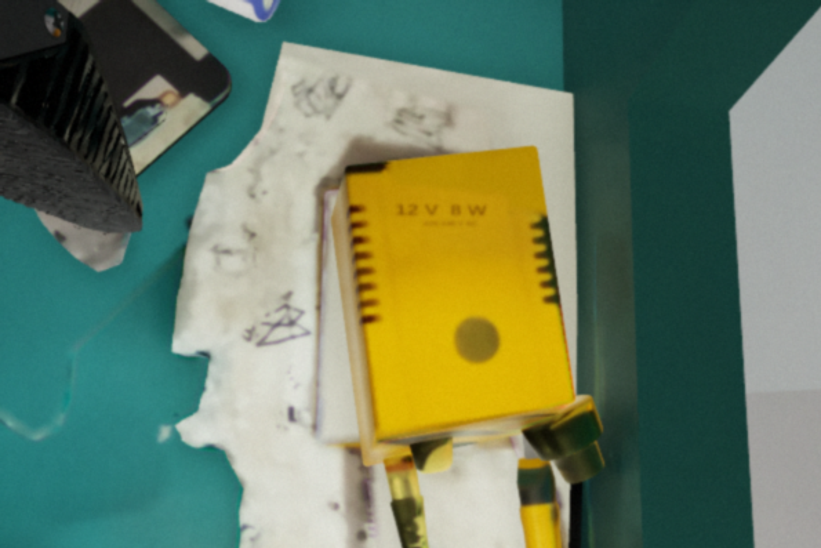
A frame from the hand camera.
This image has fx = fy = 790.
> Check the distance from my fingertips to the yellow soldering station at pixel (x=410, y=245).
About 0.083 m from the yellow soldering station.
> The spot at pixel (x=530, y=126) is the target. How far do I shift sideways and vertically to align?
Move 0.096 m right and 0.110 m up.
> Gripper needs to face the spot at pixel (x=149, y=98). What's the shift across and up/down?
Move 0.031 m left and 0.109 m up to align with the spot at pixel (x=149, y=98).
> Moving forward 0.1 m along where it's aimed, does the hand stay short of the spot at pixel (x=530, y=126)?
no
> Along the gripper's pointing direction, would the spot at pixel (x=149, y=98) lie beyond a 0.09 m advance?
no
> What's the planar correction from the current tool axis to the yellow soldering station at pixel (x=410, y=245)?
The sideways and vertical offset from the gripper's axis to the yellow soldering station at pixel (x=410, y=245) is 0.061 m right and 0.052 m up.
